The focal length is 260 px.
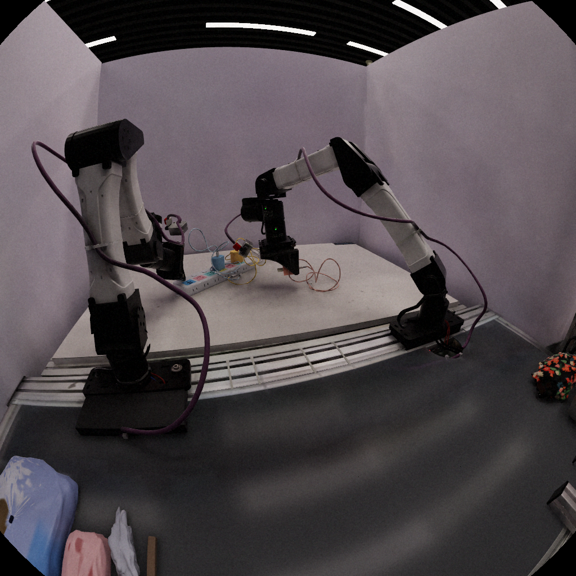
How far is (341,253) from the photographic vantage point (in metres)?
1.092

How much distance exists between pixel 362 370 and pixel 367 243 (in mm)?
951

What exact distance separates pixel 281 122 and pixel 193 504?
1.251 metres

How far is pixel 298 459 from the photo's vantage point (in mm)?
278

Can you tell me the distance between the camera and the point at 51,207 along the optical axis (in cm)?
51.1

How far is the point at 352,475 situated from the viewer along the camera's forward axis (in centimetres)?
25.3

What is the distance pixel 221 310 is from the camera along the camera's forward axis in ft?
2.080

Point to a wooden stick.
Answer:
(151, 540)

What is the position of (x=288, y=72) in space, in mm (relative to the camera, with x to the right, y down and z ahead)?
(1, -966, 886)

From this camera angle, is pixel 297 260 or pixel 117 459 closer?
pixel 117 459

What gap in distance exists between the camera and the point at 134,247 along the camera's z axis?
439mm

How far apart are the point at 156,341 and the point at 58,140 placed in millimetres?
719

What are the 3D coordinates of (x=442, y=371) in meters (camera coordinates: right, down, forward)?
(0.290, 0.157, 0.411)

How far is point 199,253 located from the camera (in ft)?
3.602

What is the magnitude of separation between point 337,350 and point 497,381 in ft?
1.105

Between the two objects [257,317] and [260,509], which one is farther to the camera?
[257,317]

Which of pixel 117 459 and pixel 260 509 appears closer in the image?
pixel 260 509

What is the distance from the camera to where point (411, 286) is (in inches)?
30.56

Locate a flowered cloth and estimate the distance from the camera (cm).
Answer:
[549, 381], 29.4 cm
